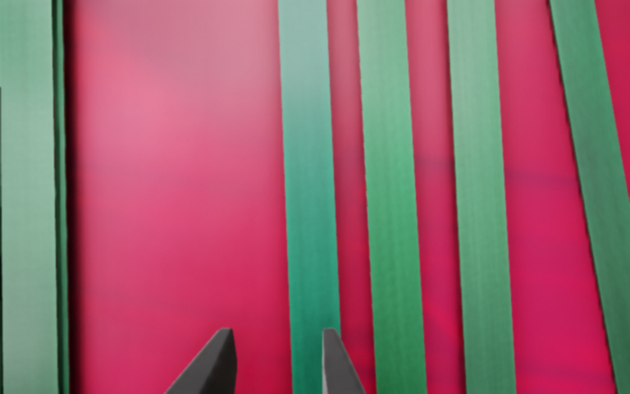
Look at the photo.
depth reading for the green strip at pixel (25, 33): 4.8 inches.
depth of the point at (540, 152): 5.3 inches.
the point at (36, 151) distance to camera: 4.7 inches.
